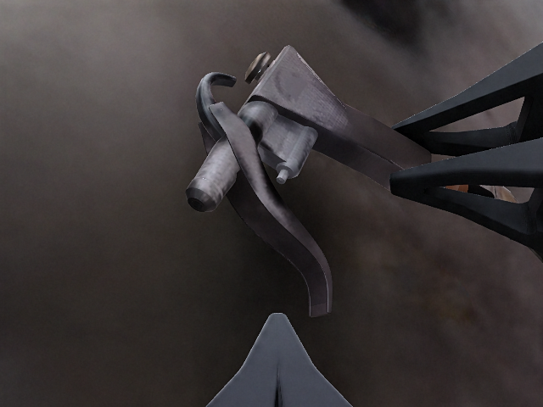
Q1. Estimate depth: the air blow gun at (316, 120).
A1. About 15.4 centimeters from the camera.

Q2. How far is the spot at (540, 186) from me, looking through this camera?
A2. The spot at (540, 186) sits about 13.6 centimeters away.

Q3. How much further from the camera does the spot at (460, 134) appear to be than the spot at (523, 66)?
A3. About 3.6 centimeters.

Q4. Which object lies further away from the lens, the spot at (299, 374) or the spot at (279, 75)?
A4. The spot at (279, 75) is the farther one.

